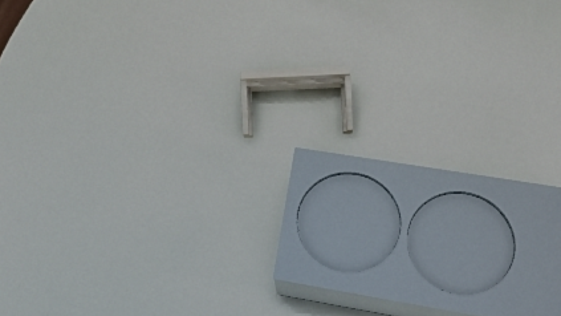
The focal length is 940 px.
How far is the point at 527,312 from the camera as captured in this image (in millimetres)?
784

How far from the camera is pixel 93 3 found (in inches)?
38.45

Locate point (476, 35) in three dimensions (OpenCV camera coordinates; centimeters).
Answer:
(19.3, -12.2, 94.4)

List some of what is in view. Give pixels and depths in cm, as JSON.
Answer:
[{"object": "grey box", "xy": [496, 230], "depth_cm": 81.1}, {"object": "small wooden holder", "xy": [344, 82], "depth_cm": 90.1}]

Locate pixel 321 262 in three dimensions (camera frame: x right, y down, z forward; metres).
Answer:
(0.034, 0.088, 0.808)

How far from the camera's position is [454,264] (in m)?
0.803

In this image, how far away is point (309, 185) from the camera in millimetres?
828

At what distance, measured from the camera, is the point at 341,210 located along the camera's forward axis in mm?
822

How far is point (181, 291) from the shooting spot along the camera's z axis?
86.9 cm

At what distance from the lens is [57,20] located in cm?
97.2

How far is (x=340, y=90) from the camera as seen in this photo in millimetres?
930
